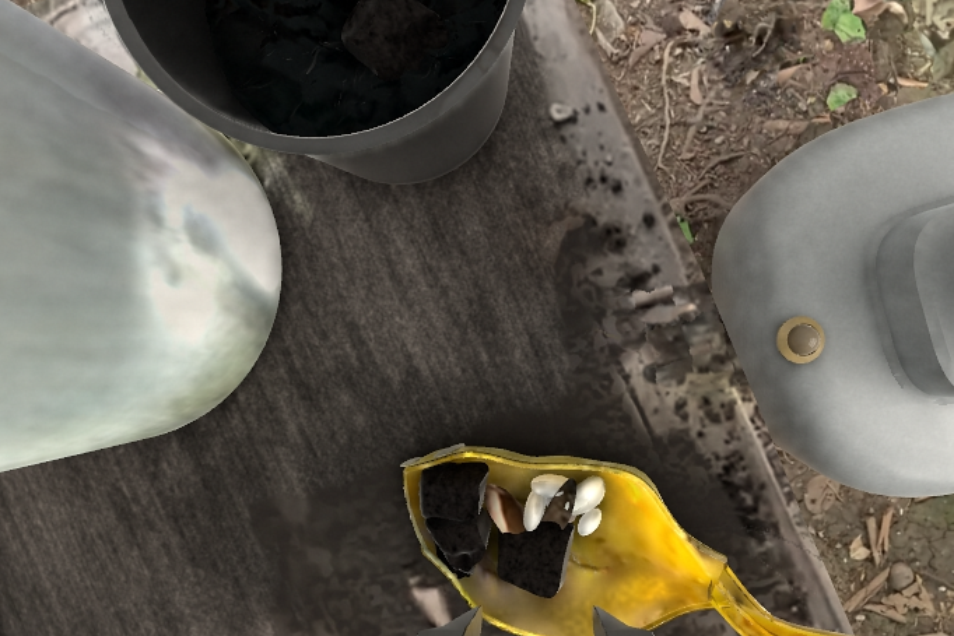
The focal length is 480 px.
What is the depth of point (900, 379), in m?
0.65
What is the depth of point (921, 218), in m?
0.60
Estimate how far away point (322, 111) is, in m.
0.20
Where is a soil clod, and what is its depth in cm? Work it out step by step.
Pixel: (535, 555)
Opposite edges: (498, 555), (567, 561)
Span in pixels = √((567 − 498)² + (561 − 555)²) = 69 px
True span ≈ 3.3 cm
Depth = focal length × true span ÷ span in pixels = 480 × 3.3 ÷ 69 = 23.0 cm
